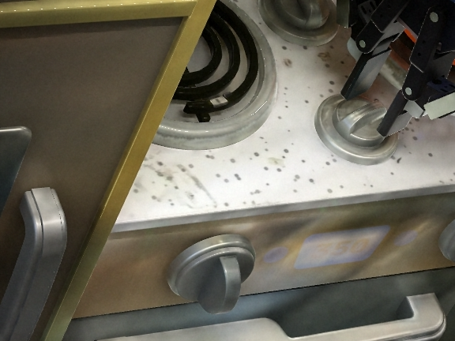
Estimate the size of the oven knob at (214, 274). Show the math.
Actual span: about 3.3 cm
Edge pixels: (190, 262), (240, 287)
Apparent span = sqrt((240 - 190)^2 + (287 - 262)^2) = 56 px
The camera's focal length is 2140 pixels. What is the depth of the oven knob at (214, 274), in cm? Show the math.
Distance from the camera = focal length * actual span / apparent span = 2140 * 3.3 / 56 = 126.1 cm
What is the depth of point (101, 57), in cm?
105.8
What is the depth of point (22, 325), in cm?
116.5
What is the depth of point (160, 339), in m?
1.307
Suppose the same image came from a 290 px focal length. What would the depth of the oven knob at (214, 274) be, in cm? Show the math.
Distance from the camera = focal length * actual span / apparent span = 290 * 3.3 / 56 = 17.1 cm
